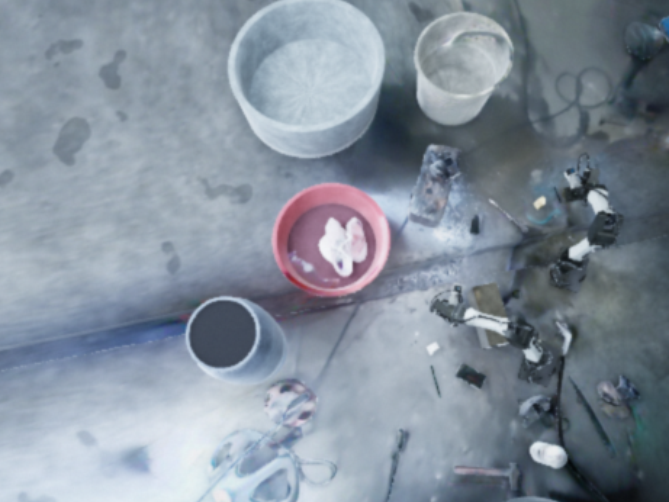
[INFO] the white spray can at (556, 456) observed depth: 6.4 ft.
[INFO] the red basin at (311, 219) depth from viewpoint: 8.0 ft.
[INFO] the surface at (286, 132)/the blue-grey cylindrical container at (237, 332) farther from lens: The surface at (286, 132).
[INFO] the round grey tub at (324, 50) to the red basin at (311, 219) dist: 3.2 ft.
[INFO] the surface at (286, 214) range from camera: 7.6 ft.
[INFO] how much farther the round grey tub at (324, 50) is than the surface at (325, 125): 1.4 ft.
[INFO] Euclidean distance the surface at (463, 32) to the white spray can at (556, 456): 6.4 ft.
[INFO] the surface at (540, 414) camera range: 7.1 ft.
